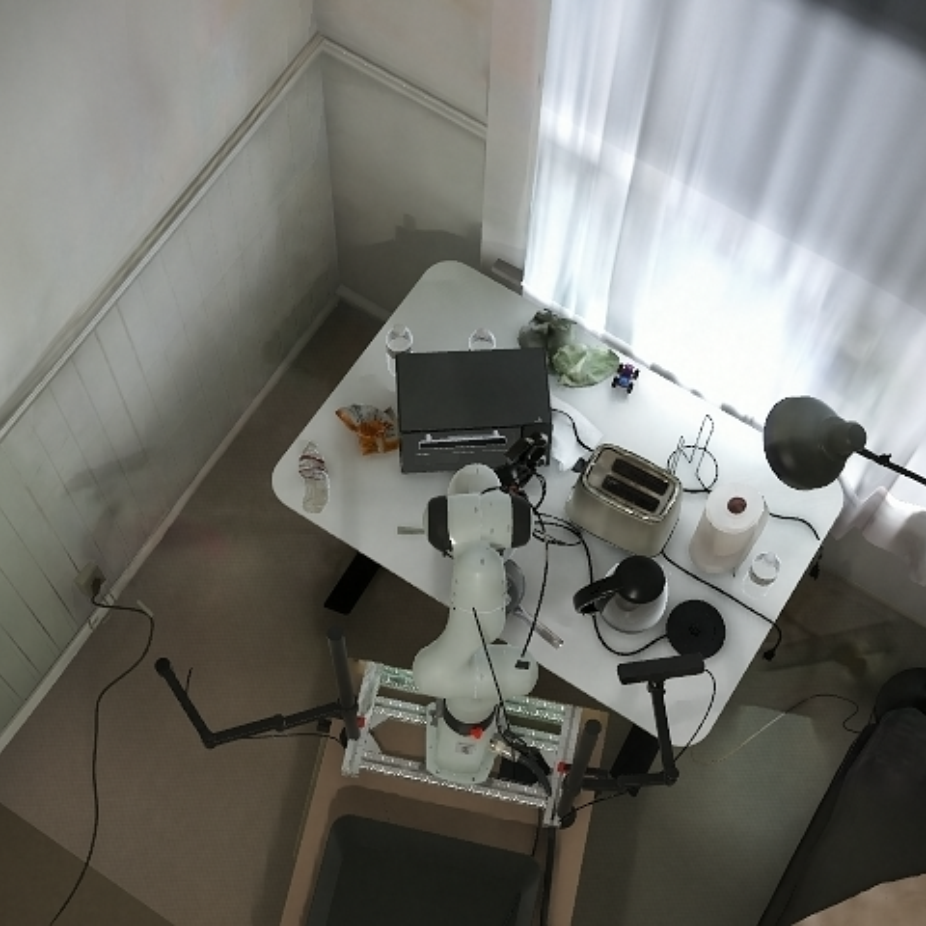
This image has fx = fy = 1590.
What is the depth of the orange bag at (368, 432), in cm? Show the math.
Actual span ≈ 12.0 cm
Endpoints: (365, 405), (371, 453)
Apparent span = √((371 - 365)² + (453 - 405)²) = 48 px
Distance from the camera = focal length × actual span / apparent span = 1590 × 12.0 / 48 = 397.5 cm
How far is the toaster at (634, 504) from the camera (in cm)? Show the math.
Actual span ≈ 24.9 cm
Endpoints: (579, 477), (674, 525)
Apparent span = √((674 - 579)² + (525 - 477)²) = 106 px
Distance from the camera = focal length × actual span / apparent span = 1590 × 24.9 / 106 = 373.5 cm
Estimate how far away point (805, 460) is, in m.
3.25
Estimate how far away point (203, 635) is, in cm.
444.6
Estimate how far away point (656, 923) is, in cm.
415.7
